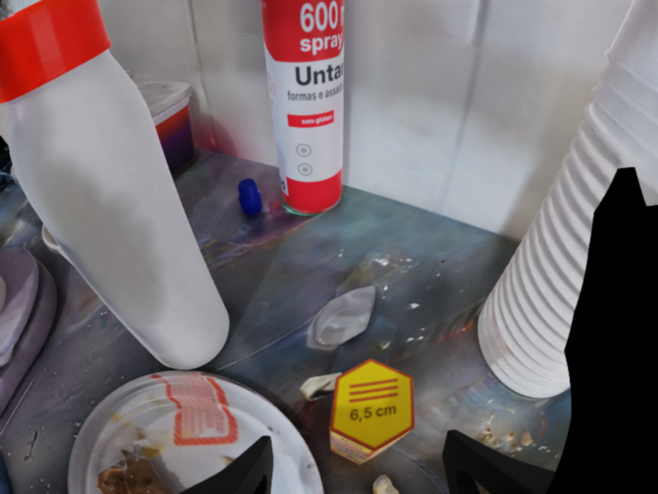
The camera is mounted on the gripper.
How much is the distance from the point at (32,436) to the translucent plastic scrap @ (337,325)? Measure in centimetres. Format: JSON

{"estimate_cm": 26.8}

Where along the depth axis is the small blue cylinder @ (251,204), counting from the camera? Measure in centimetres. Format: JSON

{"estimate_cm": 30.5}

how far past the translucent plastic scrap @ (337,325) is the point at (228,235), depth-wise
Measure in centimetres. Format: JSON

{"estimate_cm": 6.6}

